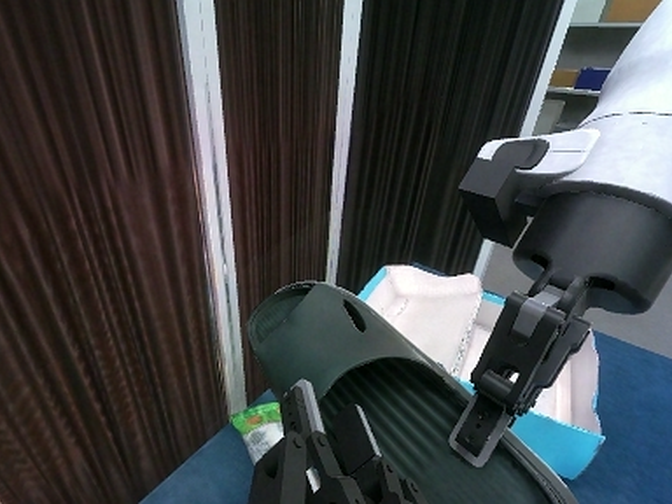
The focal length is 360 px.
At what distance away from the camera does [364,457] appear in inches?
8.40

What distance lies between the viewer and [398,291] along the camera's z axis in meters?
0.913

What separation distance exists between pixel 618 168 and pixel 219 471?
0.587 m

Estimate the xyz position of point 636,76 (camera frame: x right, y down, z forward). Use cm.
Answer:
(17.9, -10.7, 24.0)

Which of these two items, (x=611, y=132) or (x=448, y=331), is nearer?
(x=611, y=132)

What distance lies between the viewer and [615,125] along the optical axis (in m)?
0.229

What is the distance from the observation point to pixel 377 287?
85.5cm

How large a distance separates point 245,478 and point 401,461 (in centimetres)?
38.0

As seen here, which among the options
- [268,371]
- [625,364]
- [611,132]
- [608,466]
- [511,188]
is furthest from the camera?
[625,364]

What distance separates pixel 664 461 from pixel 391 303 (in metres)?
0.505

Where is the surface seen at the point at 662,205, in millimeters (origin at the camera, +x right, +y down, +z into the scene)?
(170, -25, 211)

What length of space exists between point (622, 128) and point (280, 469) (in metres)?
0.258

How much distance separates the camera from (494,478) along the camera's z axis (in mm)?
221

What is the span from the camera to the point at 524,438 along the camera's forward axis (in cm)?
57.8

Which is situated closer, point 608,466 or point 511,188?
point 511,188

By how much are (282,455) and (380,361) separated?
14.2 centimetres

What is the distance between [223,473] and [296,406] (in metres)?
0.434

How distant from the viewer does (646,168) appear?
212 millimetres

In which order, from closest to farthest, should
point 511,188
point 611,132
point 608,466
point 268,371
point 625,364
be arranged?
point 611,132, point 511,188, point 268,371, point 608,466, point 625,364

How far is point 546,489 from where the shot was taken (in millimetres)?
206

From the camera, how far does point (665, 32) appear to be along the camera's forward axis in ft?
0.775

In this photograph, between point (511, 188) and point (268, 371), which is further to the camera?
point (268, 371)

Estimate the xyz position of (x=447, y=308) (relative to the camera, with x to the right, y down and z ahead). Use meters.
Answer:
(0.231, 0.121, 0.797)
